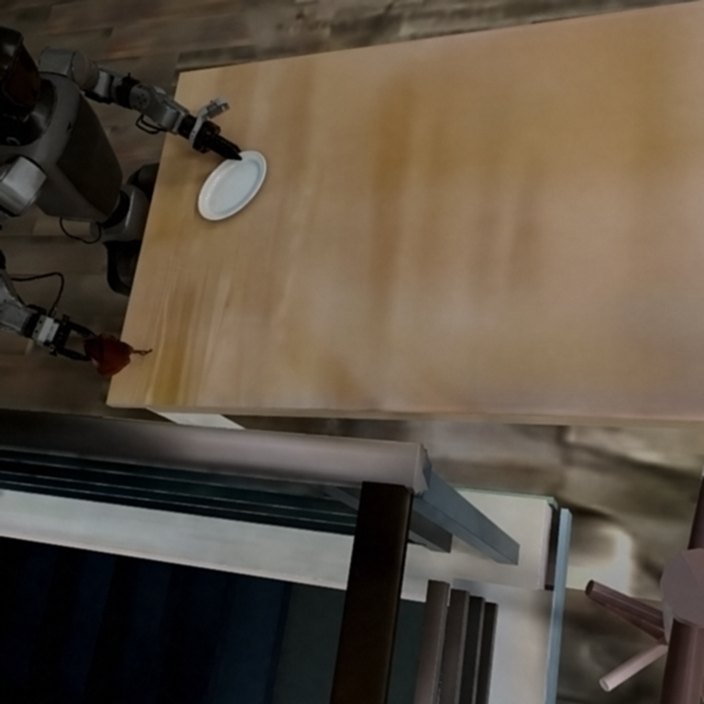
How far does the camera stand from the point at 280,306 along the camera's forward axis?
1.628 m

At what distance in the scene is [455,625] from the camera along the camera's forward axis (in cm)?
145.3

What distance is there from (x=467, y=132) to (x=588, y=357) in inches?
20.45

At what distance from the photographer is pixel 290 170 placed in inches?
68.30

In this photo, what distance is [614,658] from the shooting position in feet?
6.205

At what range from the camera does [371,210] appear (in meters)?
1.633

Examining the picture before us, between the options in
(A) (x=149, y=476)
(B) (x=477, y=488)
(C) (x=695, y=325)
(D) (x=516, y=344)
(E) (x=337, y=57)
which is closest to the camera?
(C) (x=695, y=325)

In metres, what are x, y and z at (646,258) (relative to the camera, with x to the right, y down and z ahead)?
(0.497, -0.159, 1.411)

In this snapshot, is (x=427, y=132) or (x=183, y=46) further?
(x=183, y=46)

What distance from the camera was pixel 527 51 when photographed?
1.635m

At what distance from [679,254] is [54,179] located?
113.3 centimetres

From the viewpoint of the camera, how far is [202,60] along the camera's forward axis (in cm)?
301.4

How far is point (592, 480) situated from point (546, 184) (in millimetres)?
848

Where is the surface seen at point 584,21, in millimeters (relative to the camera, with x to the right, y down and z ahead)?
(449, -638, 1614)

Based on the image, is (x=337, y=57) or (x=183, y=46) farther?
(x=183, y=46)

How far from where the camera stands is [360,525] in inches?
44.83

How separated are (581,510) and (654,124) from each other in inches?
37.82
